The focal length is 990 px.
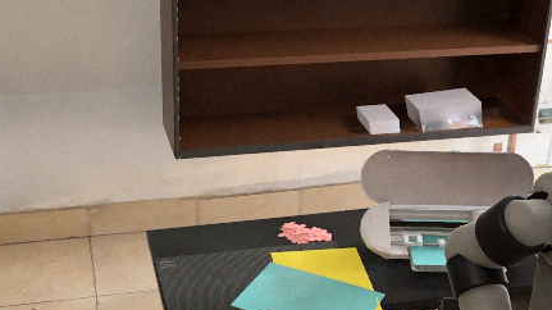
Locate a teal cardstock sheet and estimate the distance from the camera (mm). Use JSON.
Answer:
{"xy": [343, 302], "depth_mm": 2219}

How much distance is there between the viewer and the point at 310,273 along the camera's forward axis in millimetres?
2328

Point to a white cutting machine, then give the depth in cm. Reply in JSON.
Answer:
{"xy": [462, 173], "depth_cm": 242.9}

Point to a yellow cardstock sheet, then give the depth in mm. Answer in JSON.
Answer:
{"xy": [327, 265], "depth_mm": 2364}

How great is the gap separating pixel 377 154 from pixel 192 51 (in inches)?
48.98

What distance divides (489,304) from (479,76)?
2.655 m

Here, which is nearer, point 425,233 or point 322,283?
point 322,283

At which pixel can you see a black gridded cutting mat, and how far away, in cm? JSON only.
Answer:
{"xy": [196, 287], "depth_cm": 226.6}

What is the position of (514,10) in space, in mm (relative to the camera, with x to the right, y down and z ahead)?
(948, -573, 3910)

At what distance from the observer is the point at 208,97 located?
3.784 meters

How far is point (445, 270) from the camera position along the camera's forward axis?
2297 mm

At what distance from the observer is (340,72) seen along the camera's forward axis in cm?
387.8

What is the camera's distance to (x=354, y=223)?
8.412ft

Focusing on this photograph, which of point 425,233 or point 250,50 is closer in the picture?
point 425,233

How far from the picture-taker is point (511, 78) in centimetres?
397.3

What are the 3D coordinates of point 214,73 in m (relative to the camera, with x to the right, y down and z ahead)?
(-0.231, -0.307, 3.748)

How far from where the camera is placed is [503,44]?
12.148 ft

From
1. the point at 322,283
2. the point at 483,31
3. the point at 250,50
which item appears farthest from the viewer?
the point at 483,31

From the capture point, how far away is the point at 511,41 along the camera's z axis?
147.03 inches

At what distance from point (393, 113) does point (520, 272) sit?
1.607m

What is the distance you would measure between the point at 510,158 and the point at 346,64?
1524 millimetres
